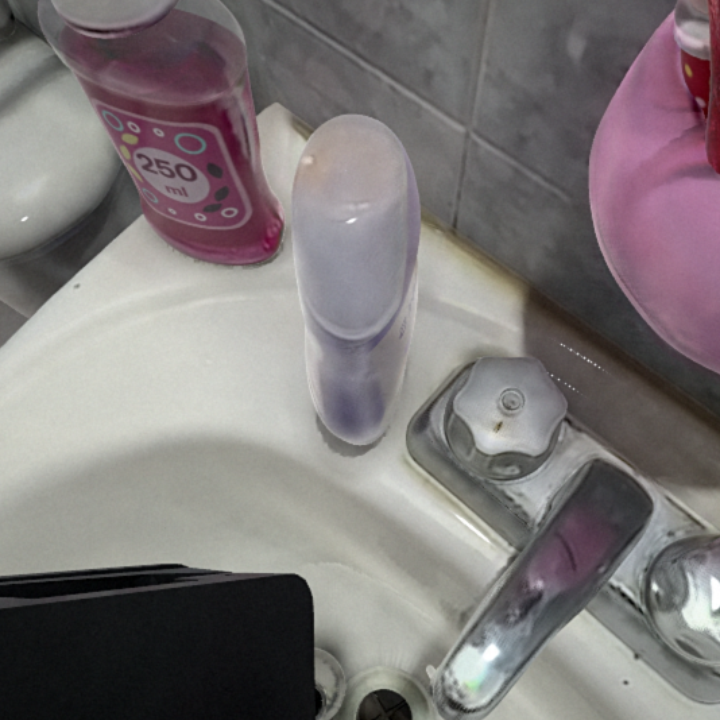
I'd like the distance from the camera to the spot at (167, 568). In mm, please.
About 123mm.

I'd like the distance from the camera to the purple soap bottle located at (362, 161). In mm, please.
About 179mm.

I'd like the distance from the camera to the faucet handle located at (507, 393). In mm, please.
About 259mm.

I'd like the distance from the camera to the white ceramic sink located at (379, 709). In mm, please.
About 423mm.

I'd like the distance from the camera to the spot at (326, 411). In mm, please.
About 258mm.

I'd like the distance from the camera to the spot at (112, 655). In mm, please.
About 81mm.

the depth at the spot at (486, 421) (mm)?
Roughly 255mm.

Which sits in front relative to the camera, the spot at (696, 92) or the pink mouthwash bottle located at (174, 135)?
The nearer one is the spot at (696, 92).

